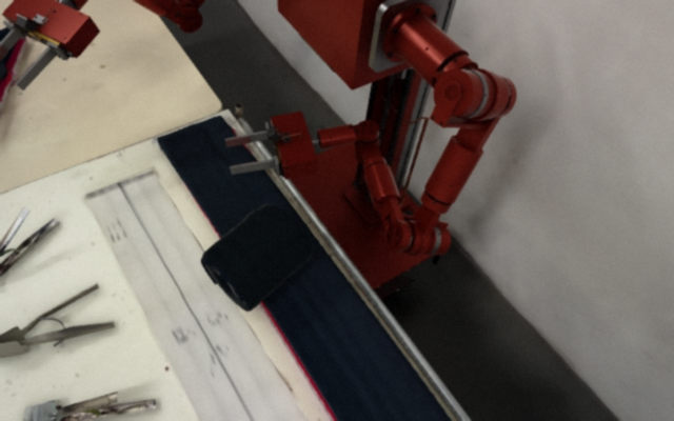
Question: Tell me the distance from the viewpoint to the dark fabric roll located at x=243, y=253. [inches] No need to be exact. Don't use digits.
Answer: thirty-six inches

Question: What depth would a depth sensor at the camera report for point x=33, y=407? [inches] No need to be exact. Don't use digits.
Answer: thirty-four inches

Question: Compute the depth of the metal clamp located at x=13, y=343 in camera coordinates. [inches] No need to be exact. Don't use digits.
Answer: thirty-five inches

